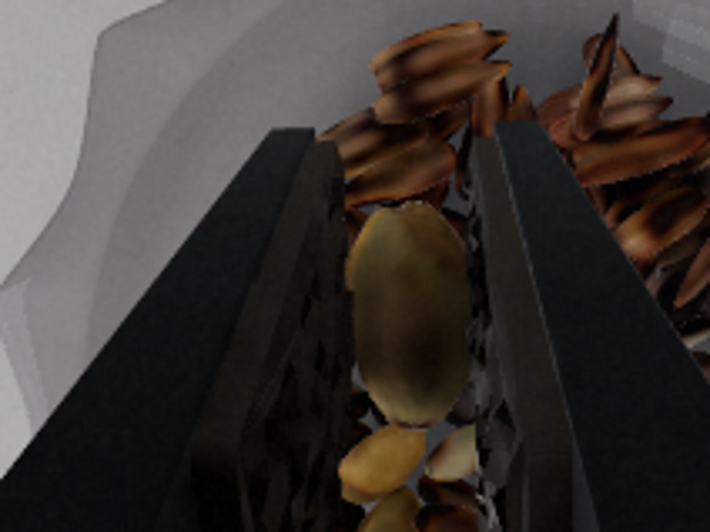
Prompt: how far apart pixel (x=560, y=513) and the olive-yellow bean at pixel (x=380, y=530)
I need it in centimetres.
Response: 14.0 cm.

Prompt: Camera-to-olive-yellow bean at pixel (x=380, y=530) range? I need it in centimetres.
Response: 17.0 cm.

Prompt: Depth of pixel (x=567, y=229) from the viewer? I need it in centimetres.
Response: 5.3 cm.

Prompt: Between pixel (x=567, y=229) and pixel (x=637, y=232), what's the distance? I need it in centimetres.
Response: 10.6 cm.

